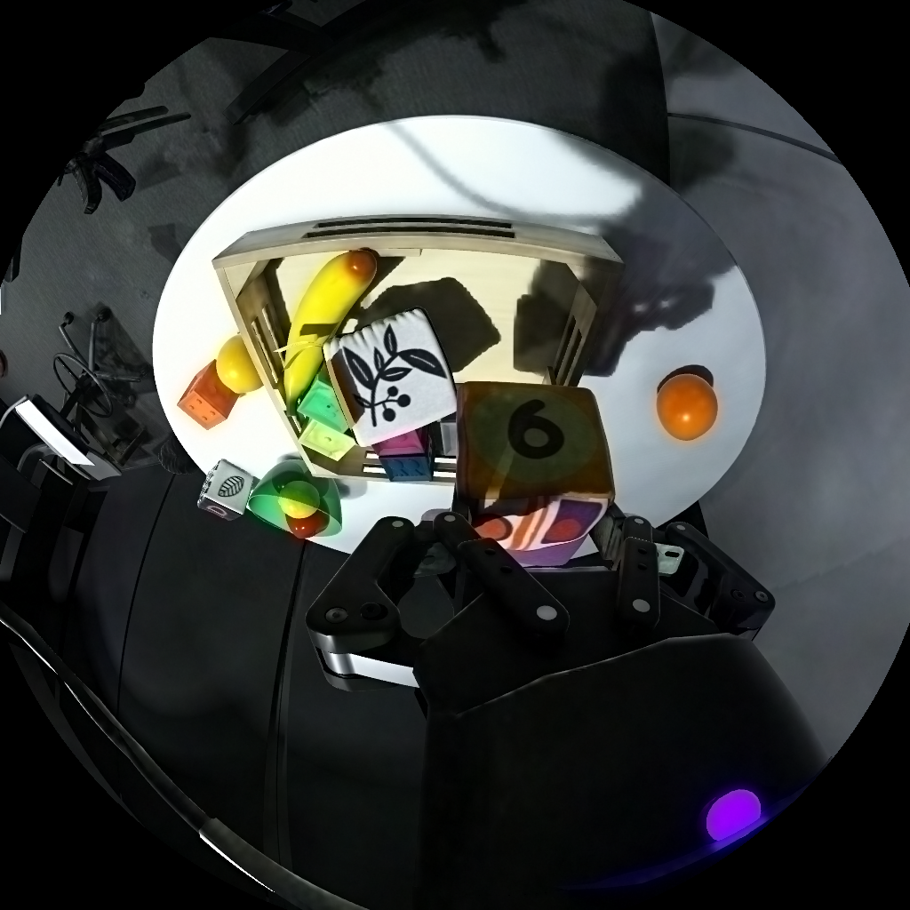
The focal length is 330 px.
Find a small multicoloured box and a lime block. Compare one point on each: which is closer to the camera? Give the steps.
Small multicoloured box: pixel (538, 484), depth ≈ 13.5 cm
Lime block: pixel (332, 443), depth ≈ 34.4 cm
Comparison: 13.5 < 34.4
Answer: small multicoloured box
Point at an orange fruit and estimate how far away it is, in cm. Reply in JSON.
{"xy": [681, 406], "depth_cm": 27.4}
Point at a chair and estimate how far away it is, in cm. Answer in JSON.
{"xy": [104, 316], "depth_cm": 84.4}
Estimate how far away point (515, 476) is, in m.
0.138
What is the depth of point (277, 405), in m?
0.296
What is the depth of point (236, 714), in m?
0.848
